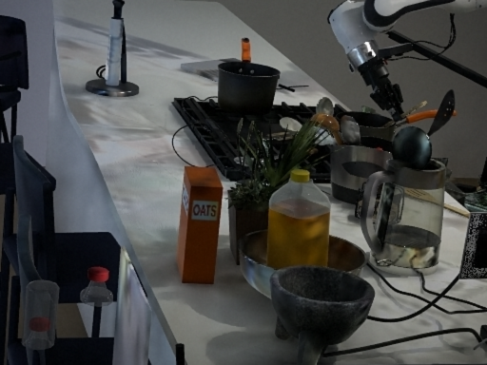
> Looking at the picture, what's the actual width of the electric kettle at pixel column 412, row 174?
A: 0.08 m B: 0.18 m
B
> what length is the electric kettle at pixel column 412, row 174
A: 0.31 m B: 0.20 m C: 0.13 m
A
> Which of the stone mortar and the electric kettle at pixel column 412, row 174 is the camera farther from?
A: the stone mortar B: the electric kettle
B
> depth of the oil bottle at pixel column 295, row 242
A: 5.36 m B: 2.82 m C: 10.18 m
B
